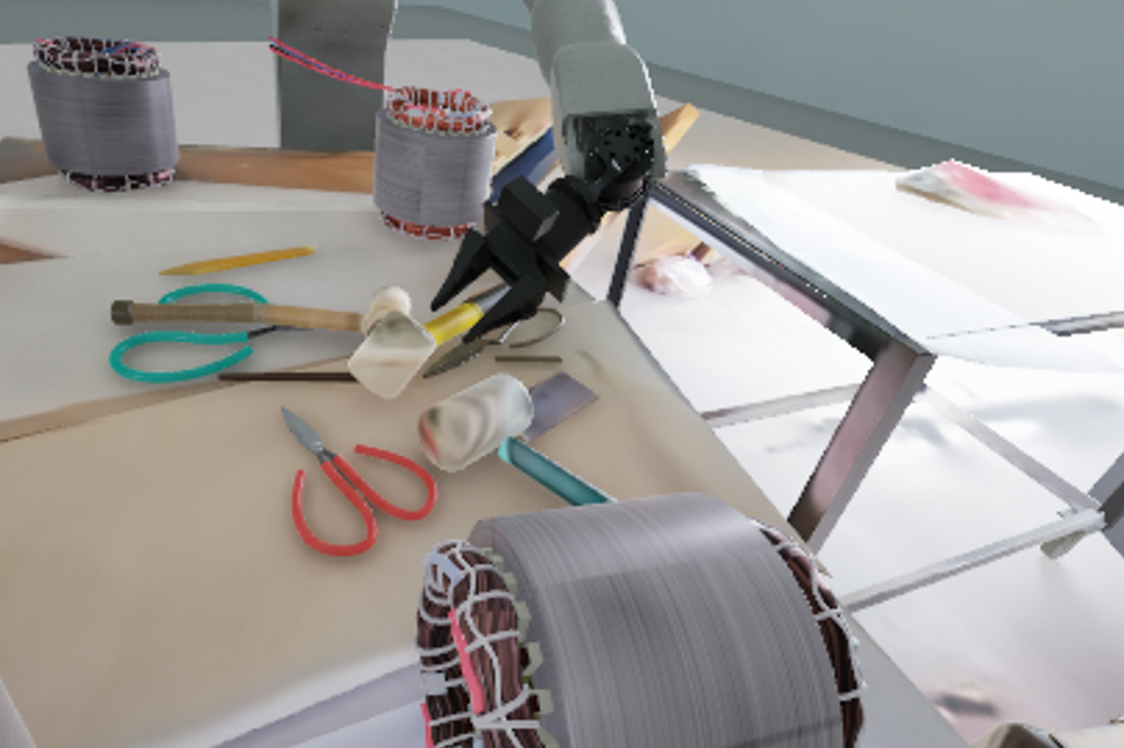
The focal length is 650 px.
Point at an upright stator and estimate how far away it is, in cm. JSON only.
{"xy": [104, 112], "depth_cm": 73.0}
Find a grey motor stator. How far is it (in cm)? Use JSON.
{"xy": [413, 198], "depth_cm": 76.3}
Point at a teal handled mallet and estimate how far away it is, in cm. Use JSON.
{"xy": [496, 399], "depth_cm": 47.7}
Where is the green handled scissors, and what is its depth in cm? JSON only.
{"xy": [157, 335], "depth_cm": 55.2}
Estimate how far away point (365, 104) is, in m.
1.18
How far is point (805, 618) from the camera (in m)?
0.24
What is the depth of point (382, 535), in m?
0.42
